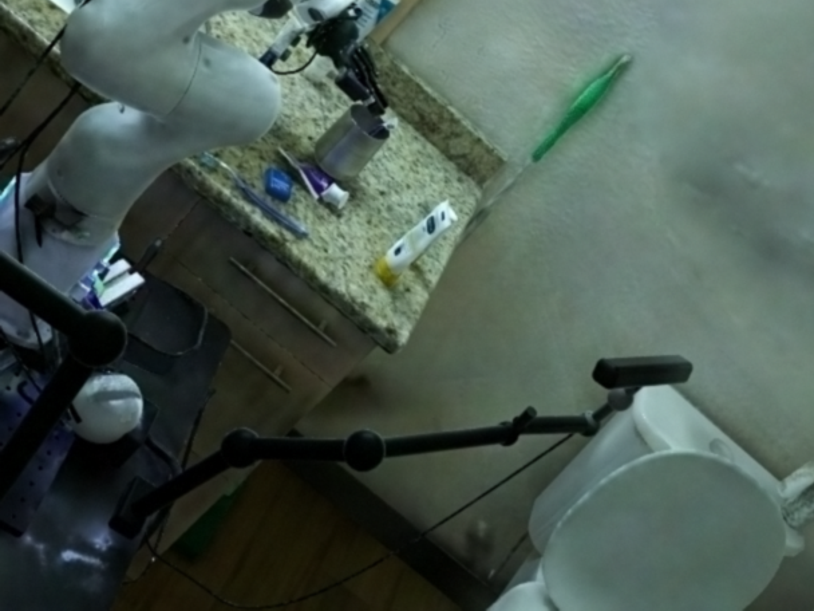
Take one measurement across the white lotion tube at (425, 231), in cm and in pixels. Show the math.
Real size ≈ 13.5 cm
Edge pixels: (388, 267), (448, 209)
Apparent size = √((448 - 388)² + (267 - 209)²) = 83 px
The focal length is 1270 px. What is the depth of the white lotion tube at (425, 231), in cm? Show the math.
Distance = focal length × real size / apparent size = 1270 × 13.5 / 83 = 206.6 cm
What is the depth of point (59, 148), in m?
1.468
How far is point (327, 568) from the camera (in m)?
2.695
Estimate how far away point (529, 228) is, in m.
2.423
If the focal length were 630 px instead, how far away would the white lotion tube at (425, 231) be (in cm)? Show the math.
Distance = focal length × real size / apparent size = 630 × 13.5 / 83 = 102.5 cm
